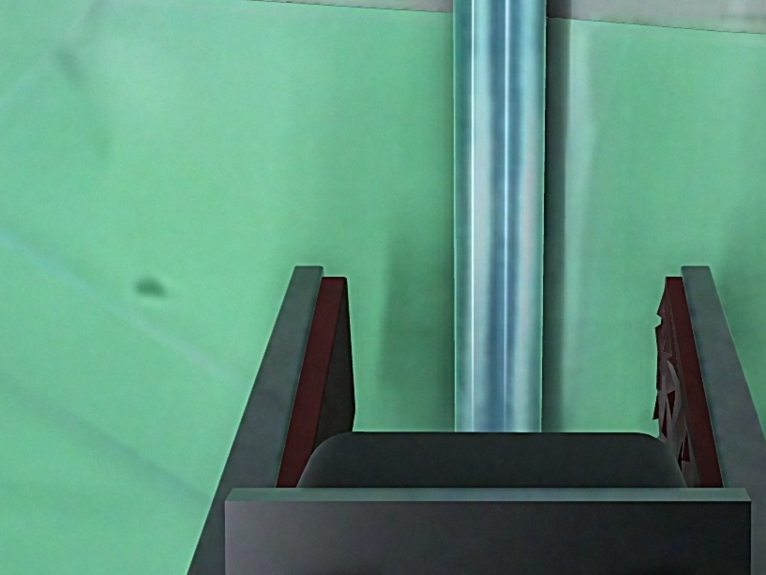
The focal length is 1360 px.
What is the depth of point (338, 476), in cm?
7.9
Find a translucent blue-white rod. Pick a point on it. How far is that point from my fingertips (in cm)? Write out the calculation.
Where the fingertips would meet: at (502, 343), depth ≈ 17.2 cm
Translucent blue-white rod: at (493, 274), depth ≈ 18.2 cm
Ahead = object depth - fingertip depth = 18.2 - 17.2 = 1.0 cm
Right of the fingertips ≈ -0.1 cm
Down from the fingertips ≈ -0.7 cm
Total distance = √(ahead² + right² + down²) = √(1.0² + (-0.1)² + (-0.7)²) = 1.2 cm
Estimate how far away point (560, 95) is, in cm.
18.8
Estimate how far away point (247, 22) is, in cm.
18.6
